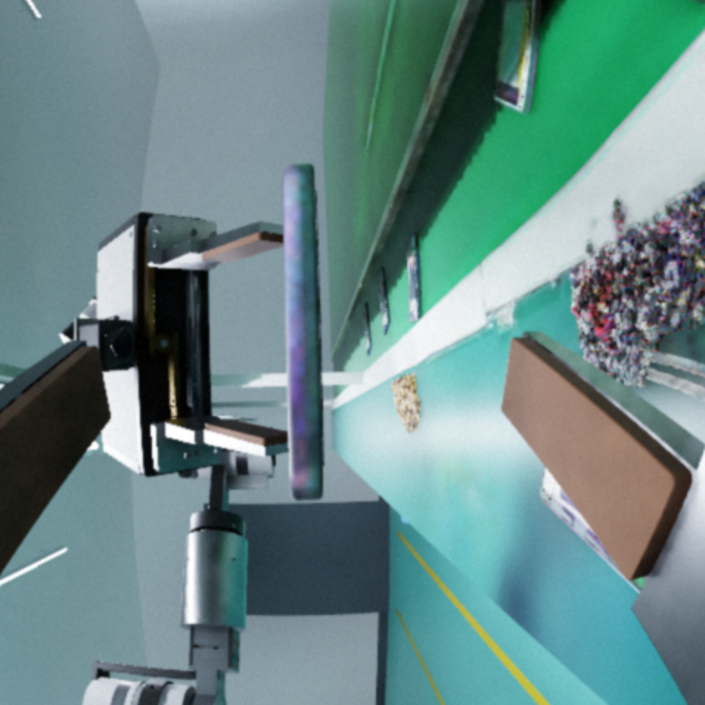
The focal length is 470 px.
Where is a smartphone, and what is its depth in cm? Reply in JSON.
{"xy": [298, 425], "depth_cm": 9.9}
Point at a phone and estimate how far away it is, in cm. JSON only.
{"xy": [512, 34], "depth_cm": 33.4}
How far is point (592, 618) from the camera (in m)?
0.240
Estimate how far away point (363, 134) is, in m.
1.334
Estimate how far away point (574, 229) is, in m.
0.275
